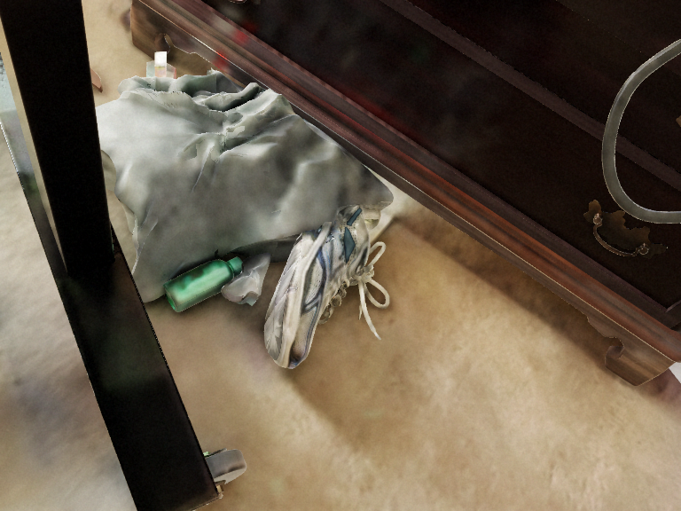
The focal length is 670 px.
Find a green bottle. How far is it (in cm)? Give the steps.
Position in the image: (205, 287)
Edge pixels: (167, 300), (242, 262)
Size in the image = sqrt((242 - 167)^2 + (300 - 262)^2) = 84 px
Actual size ≈ 10.5 cm
Distance = focal length * actual size / size in the image = 670 * 10.5 / 84 = 83.8 cm
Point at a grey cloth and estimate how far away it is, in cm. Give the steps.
Position in the image: (276, 168)
Edge pixels: (143, 78), (278, 262)
Size in the image = sqrt((278 - 143)^2 + (262 - 78)^2) = 228 px
Actual size ≈ 29.0 cm
Distance = focal length * actual size / size in the image = 670 * 29.0 / 228 = 85.2 cm
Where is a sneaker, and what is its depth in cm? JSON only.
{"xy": [330, 256], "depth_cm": 81.1}
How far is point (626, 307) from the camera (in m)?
0.839
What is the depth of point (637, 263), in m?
0.794
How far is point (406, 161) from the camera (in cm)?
88.1
